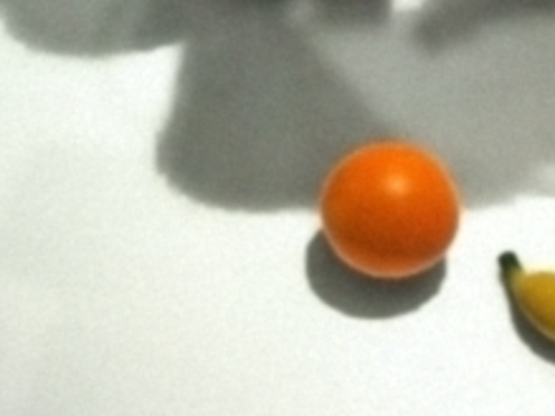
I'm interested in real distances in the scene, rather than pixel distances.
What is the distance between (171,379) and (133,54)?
22.7 centimetres

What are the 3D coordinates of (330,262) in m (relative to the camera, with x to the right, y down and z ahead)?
(0.028, 0.029, 1.250)

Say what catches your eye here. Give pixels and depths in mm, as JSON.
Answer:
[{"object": "orange fruit", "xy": [394, 237], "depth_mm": 1192}]

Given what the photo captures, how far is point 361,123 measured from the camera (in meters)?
1.311

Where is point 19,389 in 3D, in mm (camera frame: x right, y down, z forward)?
(-132, 93, 1201)

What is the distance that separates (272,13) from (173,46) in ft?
0.204

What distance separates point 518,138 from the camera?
1302 millimetres

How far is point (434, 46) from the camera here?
1346 mm

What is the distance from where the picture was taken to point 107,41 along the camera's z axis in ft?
4.433

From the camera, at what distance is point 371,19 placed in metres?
1.360

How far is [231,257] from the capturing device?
1.252 meters

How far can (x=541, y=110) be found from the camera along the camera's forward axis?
4.314 ft

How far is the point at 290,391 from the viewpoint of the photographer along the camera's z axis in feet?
3.932
